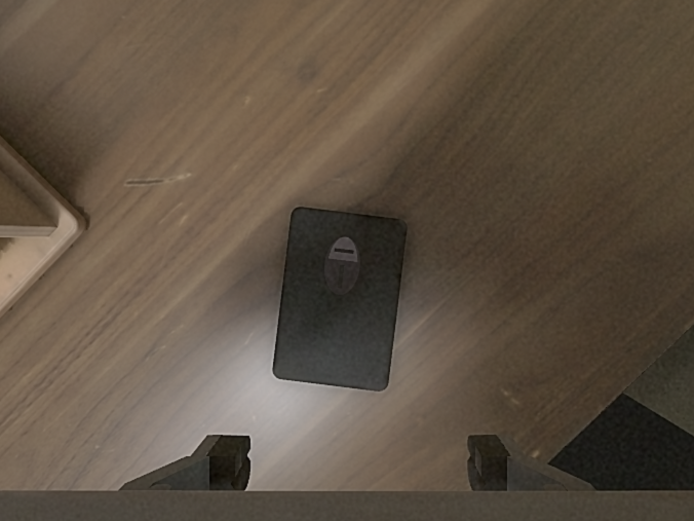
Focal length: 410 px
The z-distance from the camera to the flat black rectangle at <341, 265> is 231 millimeters.
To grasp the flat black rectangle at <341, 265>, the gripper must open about 67 millimeters.
